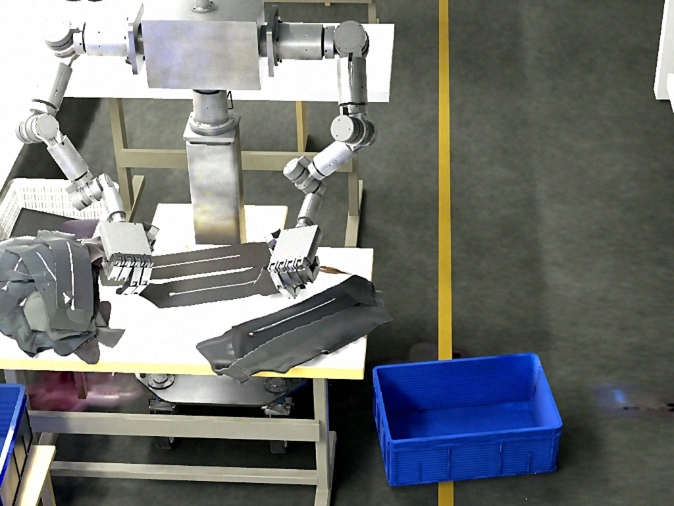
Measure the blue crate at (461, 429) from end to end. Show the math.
True size ≈ 57.9 cm
Endpoints: (376, 427), (558, 410)
Size in the image = √((558 - 376)² + (427 - 410)²) = 183 px
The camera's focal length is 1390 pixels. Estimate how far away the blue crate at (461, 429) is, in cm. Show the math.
Depth = focal length × true size / size in the image = 1390 × 57.9 / 183 = 439.8 cm
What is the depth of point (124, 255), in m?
3.822
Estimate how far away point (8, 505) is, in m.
3.669
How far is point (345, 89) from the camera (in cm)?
381.3
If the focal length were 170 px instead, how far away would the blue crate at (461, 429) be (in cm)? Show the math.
Depth = focal length × true size / size in the image = 170 × 57.9 / 183 = 53.8 cm
